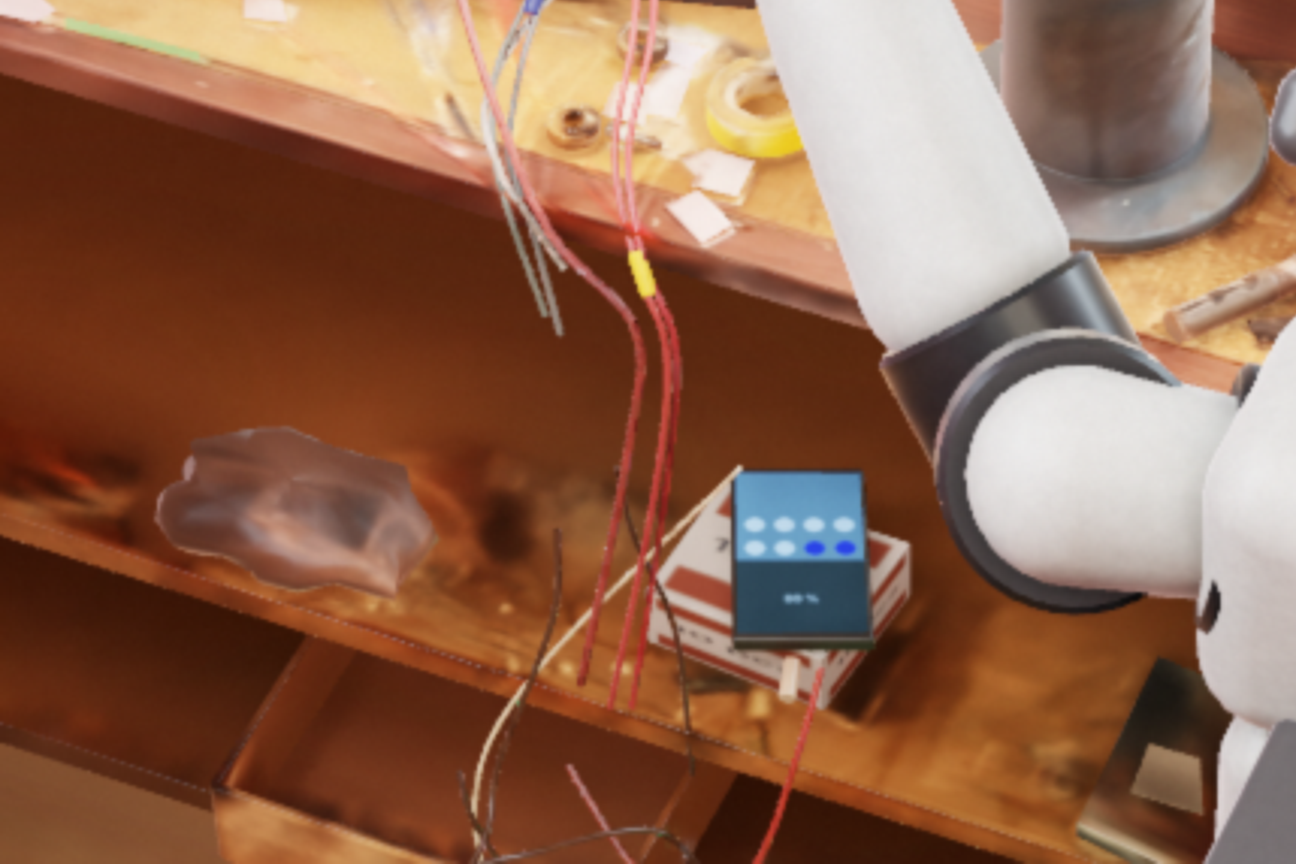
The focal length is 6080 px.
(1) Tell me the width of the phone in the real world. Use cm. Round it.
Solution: 7 cm
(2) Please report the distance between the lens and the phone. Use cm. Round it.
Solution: 308 cm
